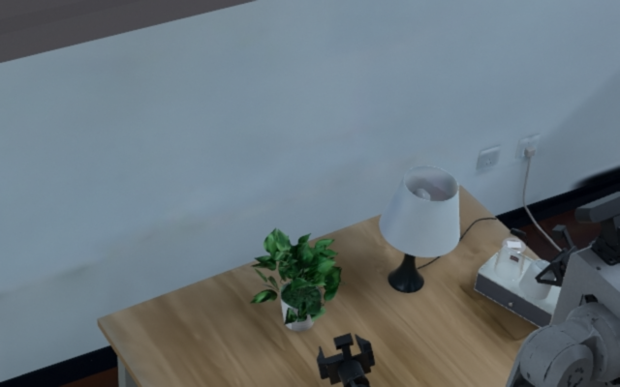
Work out how far the green plant at (317, 268) is from the camera's viewpoint. Use feet. Round it. -> 10 ft
Depth reading at the white ceramic cup at (536, 289) in feet? Round it. -> 10 ft
What's the 3D distance the spot at pixel (365, 379) to the clear glass mug at (516, 253) in feet? Round it. -> 2 ft
Is the spot at pixel (549, 339) or the spot at pixel (277, 251) the nearer one? -> The spot at pixel (549, 339)
